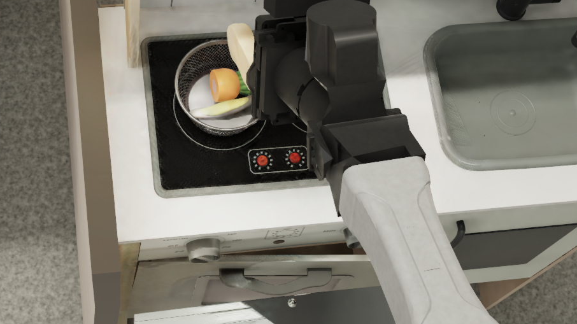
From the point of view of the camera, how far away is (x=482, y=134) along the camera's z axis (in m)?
1.330

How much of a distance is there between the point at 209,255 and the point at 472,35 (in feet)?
1.350

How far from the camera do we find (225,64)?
123.8 centimetres

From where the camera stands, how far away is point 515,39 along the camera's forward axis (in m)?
1.329

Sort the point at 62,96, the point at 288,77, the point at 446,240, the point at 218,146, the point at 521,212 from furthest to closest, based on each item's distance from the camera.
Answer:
1. the point at 62,96
2. the point at 521,212
3. the point at 218,146
4. the point at 288,77
5. the point at 446,240

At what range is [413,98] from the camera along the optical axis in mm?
1263

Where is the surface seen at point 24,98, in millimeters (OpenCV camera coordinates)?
(-467, -111, 1913)

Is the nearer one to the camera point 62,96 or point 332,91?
point 332,91

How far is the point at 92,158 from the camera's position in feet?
3.395

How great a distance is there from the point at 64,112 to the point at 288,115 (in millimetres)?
985

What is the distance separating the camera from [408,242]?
766mm

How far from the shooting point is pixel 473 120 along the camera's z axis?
1.335 metres

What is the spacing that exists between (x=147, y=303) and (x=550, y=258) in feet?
1.904

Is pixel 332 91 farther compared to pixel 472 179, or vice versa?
pixel 472 179

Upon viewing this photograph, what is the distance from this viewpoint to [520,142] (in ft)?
4.375

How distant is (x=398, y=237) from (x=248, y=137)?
464 mm

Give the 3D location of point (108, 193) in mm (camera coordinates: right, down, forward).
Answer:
(-170, 30, 1024)
